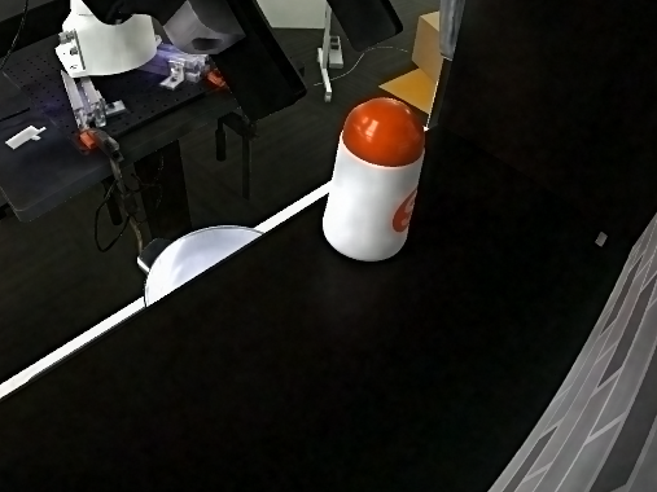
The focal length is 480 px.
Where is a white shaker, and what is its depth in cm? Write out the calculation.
Pixel: (359, 203)
Edge pixels: (333, 170), (417, 188)
Apparent size = sqrt((417 - 333)^2 + (188 - 170)^2) = 86 px
Physical size: about 3.0 cm
Distance = focal length * physical size / apparent size = 480 * 3.0 / 86 = 16.7 cm
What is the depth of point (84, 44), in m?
0.704
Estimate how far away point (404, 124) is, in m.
0.143
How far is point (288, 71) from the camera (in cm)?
12.4
